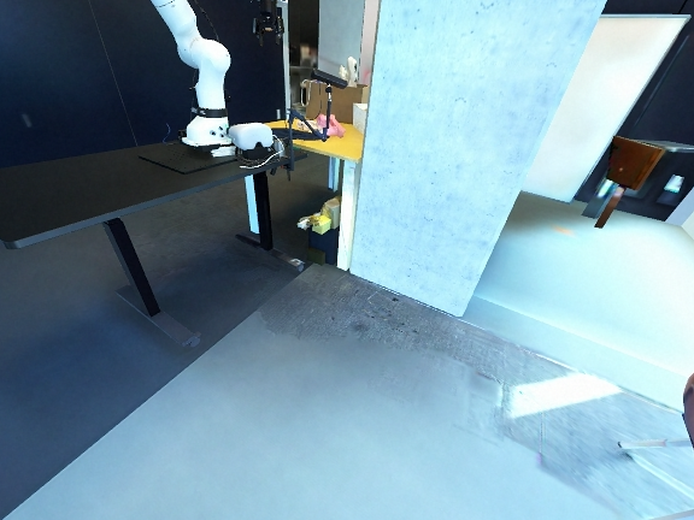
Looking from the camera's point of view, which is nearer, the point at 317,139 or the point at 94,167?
the point at 94,167

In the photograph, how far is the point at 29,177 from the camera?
39.85 inches

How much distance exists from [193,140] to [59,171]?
48.0 cm

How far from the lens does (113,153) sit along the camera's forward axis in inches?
50.54

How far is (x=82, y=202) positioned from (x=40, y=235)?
0.189 metres

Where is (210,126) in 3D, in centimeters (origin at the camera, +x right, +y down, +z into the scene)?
(-61.7, -59.8, 128.8)

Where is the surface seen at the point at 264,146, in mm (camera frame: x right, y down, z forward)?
(-395, -540, 1353)

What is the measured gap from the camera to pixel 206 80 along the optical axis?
1.203 meters

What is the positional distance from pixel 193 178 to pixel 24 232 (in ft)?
1.679

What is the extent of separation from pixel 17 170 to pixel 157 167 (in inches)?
17.03

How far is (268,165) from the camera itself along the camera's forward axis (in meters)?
1.348

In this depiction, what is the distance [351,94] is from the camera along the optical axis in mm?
2203

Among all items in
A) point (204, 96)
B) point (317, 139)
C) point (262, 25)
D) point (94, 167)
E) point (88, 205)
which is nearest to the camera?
point (88, 205)

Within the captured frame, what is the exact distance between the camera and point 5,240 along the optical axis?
718 mm

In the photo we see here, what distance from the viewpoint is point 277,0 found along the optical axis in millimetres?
1309

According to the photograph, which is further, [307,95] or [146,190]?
[307,95]

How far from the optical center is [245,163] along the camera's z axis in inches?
51.70
